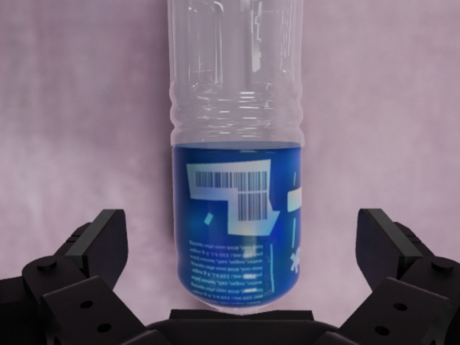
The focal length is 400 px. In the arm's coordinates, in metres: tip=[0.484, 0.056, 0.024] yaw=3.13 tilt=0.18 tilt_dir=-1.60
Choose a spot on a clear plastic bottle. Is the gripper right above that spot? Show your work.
Clear plastic bottle: pixel (235, 32)
Where the gripper would land: (239, 217)
Offset right in the picture ≈ -0.002 m
Offset up in the picture ≈ 0.076 m
Picture right, in the arm's axes = (cos(yaw), sin(yaw)) = (cos(3.13), sin(3.13)) = (-1.000, 0.012)
Picture up, in the arm's axes = (-sin(yaw), cos(yaw)) = (-0.012, -1.000)
Move = offset right · picture right + offset up · picture up = -0.002 · (-1.000, 0.012) + 0.076 · (-0.012, -1.000) = (0.001, -0.076) m
New position = tip + move = (0.484, 0.056) + (0.001, -0.076) = (0.485, -0.020) m
Distance to move = √(0.001² + (-0.076)²) = 0.076 m
Lined up (within 0.02 m)? 0.076 ≥ 0.02, so no
